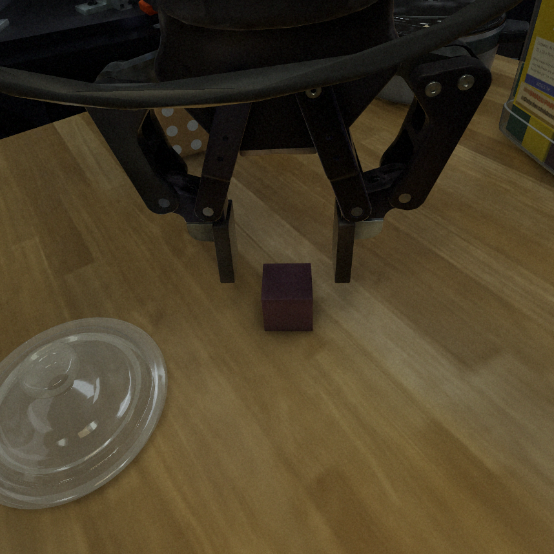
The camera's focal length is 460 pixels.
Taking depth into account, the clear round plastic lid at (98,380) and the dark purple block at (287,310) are 9.5 centimeters apart.
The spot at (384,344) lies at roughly 23.8 centimeters from the camera.
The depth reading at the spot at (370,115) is 40.5 centimeters.
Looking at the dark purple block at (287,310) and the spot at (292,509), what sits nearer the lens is the spot at (292,509).
